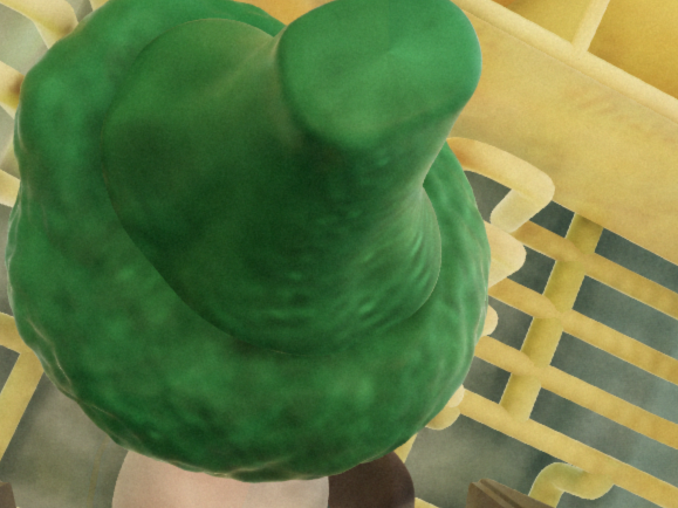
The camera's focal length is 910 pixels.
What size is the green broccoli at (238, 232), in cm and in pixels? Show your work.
Physical size ~ 4.5 cm
Edges: (8, 228), (488, 238)
Size in pixels = sqrt((488 - 8)**2 + (238 - 228)**2) = 480 px
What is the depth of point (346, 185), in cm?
6.2
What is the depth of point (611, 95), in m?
0.094
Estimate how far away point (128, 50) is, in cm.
8.2
